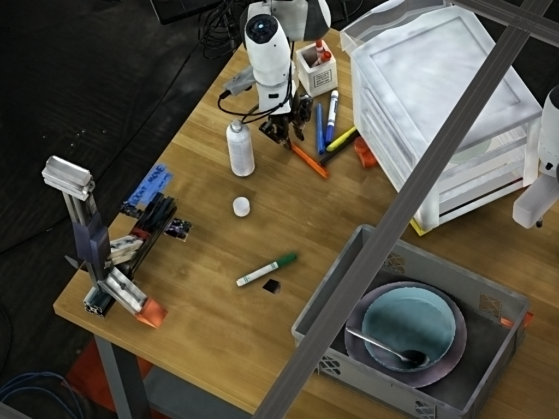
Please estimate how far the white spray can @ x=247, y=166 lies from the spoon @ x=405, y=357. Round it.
0.6m
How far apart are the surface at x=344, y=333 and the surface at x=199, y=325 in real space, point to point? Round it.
0.3m
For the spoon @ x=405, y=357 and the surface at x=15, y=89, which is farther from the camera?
The surface at x=15, y=89
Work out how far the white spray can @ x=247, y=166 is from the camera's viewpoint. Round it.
4.5m
